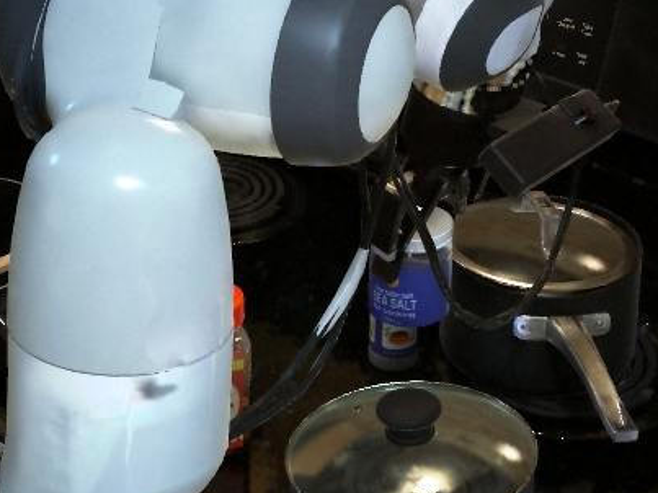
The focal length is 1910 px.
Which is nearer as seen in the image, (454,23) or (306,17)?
(306,17)

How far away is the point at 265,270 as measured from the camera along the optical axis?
1890 millimetres

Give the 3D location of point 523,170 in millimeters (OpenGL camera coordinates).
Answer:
(139, 54, -1375)

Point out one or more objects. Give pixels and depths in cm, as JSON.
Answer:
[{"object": "burner element", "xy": [242, 208], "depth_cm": 198.1}]

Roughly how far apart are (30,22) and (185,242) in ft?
0.471

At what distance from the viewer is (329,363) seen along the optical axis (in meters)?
1.750

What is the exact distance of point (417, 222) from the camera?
131.5 centimetres

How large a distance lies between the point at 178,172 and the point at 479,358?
0.841 m

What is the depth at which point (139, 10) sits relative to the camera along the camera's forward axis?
911 mm

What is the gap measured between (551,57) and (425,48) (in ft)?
1.955

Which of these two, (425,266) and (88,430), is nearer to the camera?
(88,430)

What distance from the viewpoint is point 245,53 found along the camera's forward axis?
895 mm

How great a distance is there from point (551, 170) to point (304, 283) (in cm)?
52.0

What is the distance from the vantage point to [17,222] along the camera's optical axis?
903mm

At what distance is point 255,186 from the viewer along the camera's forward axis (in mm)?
2013

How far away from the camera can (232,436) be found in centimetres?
106.5

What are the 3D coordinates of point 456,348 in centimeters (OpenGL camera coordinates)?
(11.3, -9.1, -170.4)

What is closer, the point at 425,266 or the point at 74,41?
the point at 74,41
